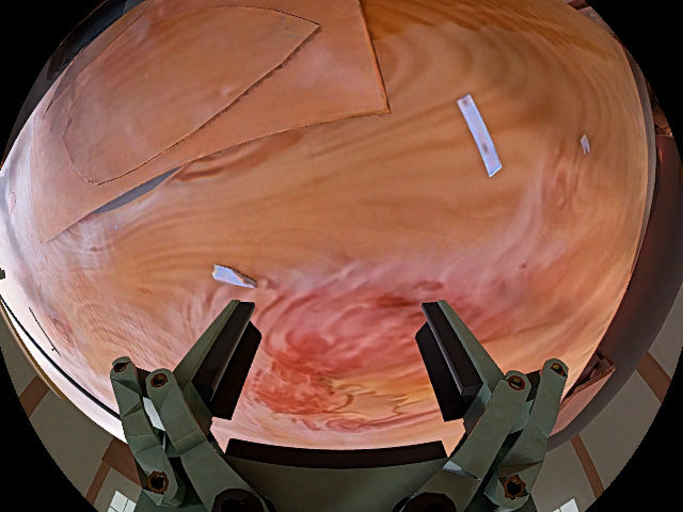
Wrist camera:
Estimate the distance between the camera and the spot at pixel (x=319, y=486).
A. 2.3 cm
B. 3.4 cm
B
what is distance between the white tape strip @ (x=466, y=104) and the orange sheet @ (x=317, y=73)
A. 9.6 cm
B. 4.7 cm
A
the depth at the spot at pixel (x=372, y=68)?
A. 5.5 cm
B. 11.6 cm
B
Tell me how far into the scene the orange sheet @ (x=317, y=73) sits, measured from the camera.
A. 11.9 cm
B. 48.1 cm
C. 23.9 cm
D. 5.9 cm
A
